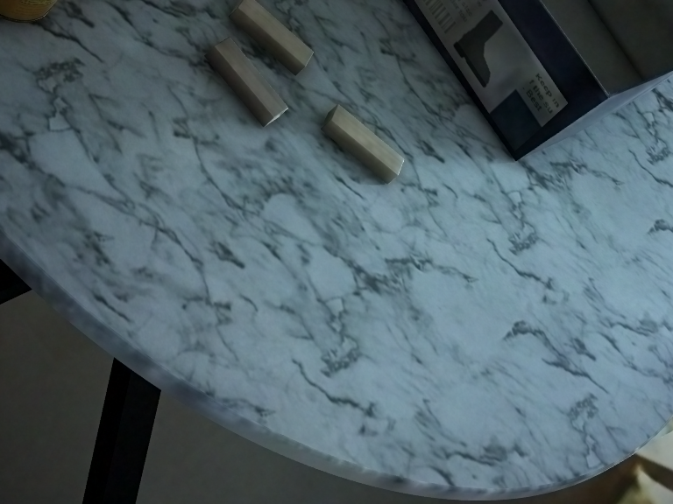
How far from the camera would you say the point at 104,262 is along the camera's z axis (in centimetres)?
118.7

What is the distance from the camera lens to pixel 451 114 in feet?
5.093

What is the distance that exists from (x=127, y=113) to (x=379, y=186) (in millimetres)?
249

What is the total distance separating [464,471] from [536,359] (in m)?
0.169

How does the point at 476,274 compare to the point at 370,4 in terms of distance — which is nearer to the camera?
the point at 476,274

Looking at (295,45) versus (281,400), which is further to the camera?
(295,45)

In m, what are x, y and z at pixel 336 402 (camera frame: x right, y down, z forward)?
(0.000, 0.113, 1.263)

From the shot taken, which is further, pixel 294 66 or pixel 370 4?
pixel 370 4

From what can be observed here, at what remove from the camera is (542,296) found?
1497 mm

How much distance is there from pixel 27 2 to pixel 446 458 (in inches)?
18.42

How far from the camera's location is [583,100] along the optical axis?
1.522m

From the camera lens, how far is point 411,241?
4.655 feet

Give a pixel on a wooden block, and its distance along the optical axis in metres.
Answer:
(257,104), 1.364 metres

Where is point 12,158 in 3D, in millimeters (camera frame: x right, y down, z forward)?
(-226, -65, 1182)

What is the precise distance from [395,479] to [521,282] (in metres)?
0.292

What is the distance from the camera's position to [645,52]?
1.795 metres

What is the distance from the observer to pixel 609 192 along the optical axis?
5.429 feet

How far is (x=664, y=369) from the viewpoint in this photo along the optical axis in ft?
5.114
